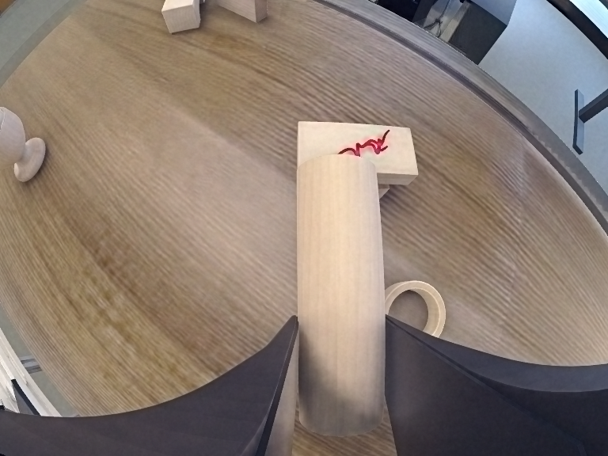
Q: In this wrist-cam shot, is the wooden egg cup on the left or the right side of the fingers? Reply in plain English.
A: Left for the wooden egg cup.
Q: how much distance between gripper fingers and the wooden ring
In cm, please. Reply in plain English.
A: It measures 8.4 cm.
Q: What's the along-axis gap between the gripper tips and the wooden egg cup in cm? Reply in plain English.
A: About 8.7 cm along the axis.
